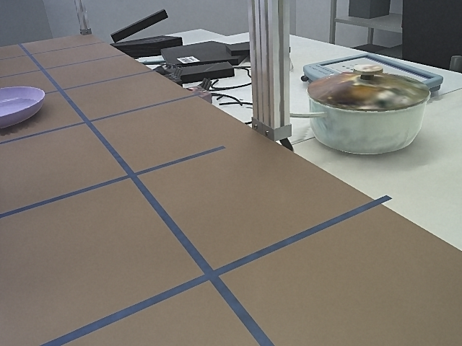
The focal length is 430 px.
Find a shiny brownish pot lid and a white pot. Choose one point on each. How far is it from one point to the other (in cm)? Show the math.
Shiny brownish pot lid: at (346, 89), depth ≈ 74.1 cm
White pot: at (327, 119), depth ≈ 74.2 cm
Gap across the image ≈ 6.1 cm
Depth gap = 74.2 - 74.1 = 0.1 cm
Distance = √(gap across the image² + depth gap²) = √(6.1² + 0.1²) = 6.1 cm
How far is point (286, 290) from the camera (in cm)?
38.7
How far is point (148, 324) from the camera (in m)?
0.364
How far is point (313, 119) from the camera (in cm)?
78.1
